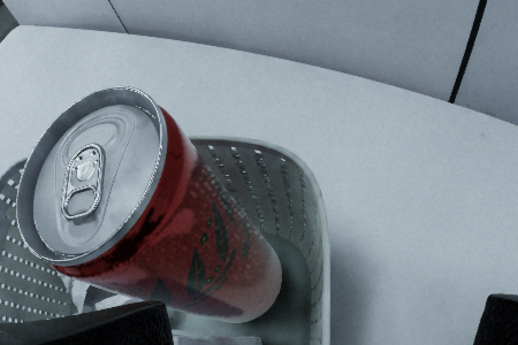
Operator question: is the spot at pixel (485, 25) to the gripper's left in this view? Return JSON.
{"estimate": false}

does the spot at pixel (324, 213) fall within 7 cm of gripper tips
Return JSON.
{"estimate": true}

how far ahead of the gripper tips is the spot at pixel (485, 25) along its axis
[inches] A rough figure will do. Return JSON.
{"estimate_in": 4}

